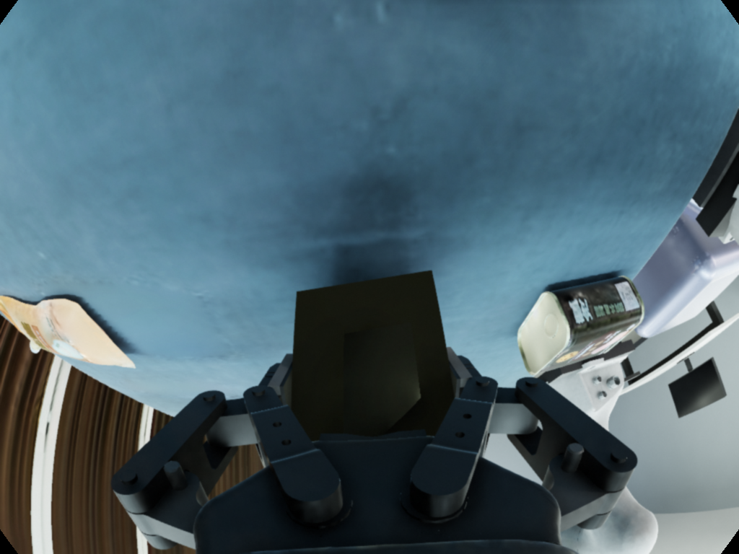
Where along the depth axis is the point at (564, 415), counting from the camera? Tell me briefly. 75 mm from the camera.
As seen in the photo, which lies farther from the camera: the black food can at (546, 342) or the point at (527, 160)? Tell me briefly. Looks like the black food can at (546, 342).
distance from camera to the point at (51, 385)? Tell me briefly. Estimated at 439 mm.
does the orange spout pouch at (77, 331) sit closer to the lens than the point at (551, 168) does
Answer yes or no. no
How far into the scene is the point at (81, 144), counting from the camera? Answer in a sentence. Its depth is about 85 mm.
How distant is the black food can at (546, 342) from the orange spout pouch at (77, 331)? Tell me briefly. Around 402 mm.
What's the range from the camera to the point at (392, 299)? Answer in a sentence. Its depth is about 139 mm.
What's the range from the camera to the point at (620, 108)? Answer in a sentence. Its depth is about 98 mm.
